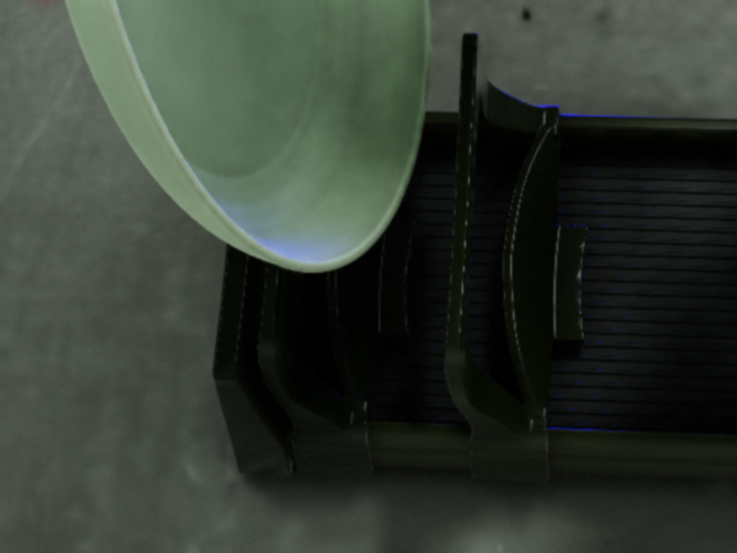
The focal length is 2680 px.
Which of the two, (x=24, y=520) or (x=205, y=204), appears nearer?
(x=205, y=204)

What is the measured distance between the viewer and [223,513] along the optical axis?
796 mm

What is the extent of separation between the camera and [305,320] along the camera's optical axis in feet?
2.654

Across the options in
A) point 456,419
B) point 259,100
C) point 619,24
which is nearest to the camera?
point 259,100

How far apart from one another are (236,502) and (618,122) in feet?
0.537

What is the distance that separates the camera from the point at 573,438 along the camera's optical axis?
30.53 inches

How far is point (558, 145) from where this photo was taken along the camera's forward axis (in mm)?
814

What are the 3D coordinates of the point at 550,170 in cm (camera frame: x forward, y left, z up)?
(81.0, -5.5, 3.2)

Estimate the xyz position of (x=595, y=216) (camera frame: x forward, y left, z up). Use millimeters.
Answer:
(817, -69, 18)

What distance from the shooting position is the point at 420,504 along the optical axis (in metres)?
0.794

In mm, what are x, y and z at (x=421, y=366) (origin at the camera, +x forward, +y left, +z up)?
(800, -16, -27)

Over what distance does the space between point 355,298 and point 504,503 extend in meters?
0.075

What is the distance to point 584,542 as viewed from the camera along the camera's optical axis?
0.786 meters

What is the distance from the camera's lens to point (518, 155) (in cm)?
82.8

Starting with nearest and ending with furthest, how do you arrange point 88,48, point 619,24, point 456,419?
point 88,48 → point 456,419 → point 619,24

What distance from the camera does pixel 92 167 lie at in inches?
33.35

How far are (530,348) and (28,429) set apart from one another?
0.155 m

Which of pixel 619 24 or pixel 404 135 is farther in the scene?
pixel 619 24

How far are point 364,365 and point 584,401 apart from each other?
0.066 metres

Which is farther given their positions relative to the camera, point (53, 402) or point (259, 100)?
point (53, 402)

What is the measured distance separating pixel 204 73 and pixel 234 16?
2.7cm

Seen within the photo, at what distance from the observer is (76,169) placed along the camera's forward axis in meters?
0.847

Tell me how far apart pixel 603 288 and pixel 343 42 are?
0.109m
